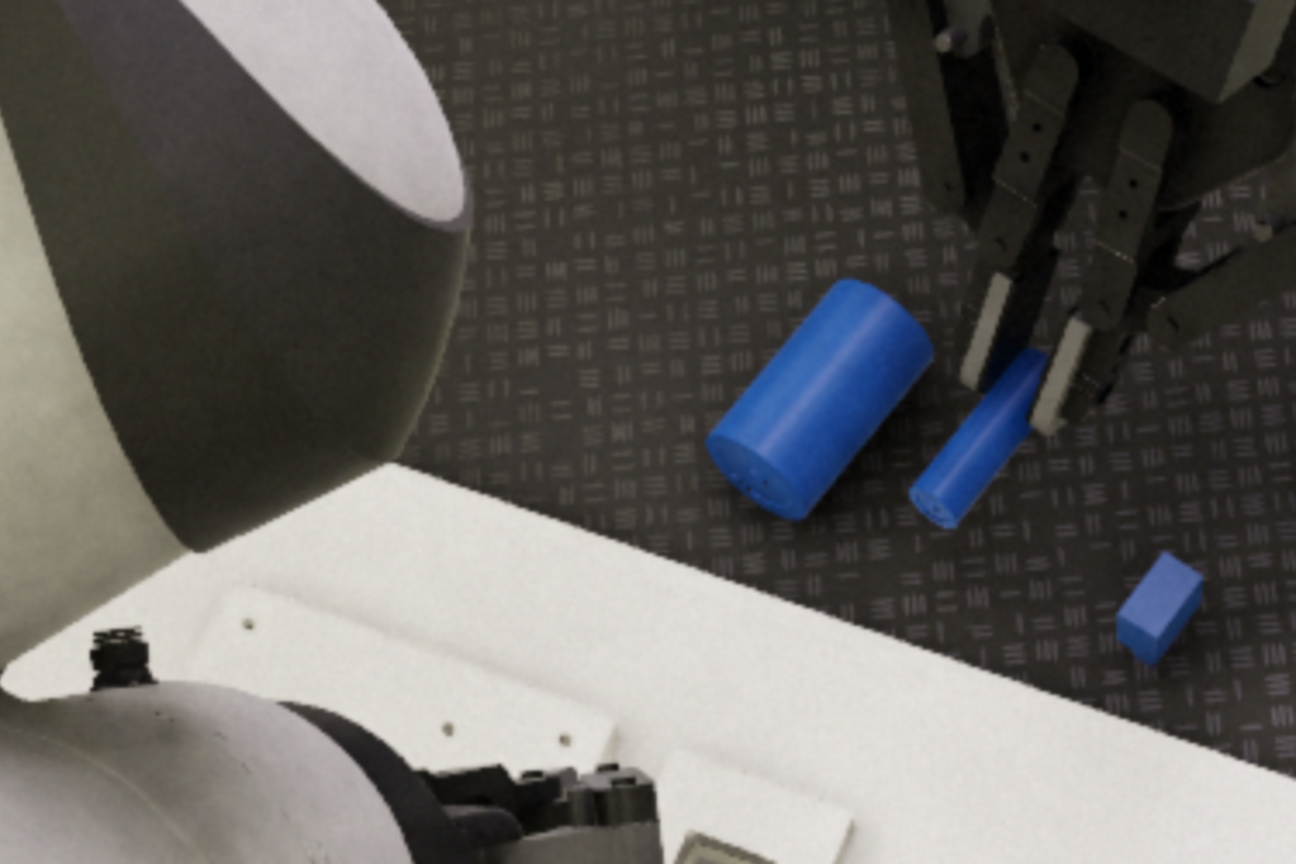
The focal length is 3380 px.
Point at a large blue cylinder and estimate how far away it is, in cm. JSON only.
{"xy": [806, 412], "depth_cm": 87.7}
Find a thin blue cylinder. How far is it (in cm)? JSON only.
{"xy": [1003, 423], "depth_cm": 84.9}
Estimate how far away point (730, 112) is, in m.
0.960
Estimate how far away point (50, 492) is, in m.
0.449
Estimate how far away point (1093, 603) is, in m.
0.884
